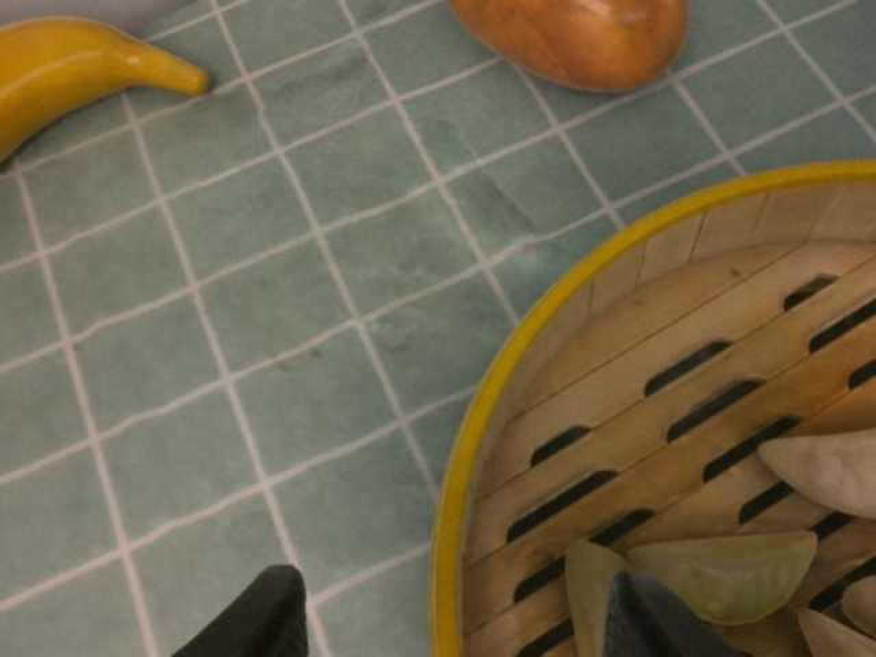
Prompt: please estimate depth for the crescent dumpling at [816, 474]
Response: Maybe 21.8 cm.

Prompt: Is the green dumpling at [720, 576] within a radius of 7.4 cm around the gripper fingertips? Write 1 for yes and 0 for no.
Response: 0

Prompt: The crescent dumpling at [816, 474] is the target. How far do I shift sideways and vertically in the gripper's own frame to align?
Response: It's 9.0 cm right and 2.4 cm down in the gripper's frame.

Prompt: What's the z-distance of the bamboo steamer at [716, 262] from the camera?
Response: Around 26.2 cm.

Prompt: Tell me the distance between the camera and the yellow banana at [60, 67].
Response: 31.7 cm from the camera.

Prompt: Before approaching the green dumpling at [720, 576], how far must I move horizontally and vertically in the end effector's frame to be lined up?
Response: Shift 6.2 cm right and 4.2 cm down.

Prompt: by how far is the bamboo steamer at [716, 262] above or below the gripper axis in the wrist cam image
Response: You need 1.9 cm up.

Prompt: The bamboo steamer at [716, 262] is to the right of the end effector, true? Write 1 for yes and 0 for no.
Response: 1

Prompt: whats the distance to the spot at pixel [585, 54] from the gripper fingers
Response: 22.0 cm in a straight line.

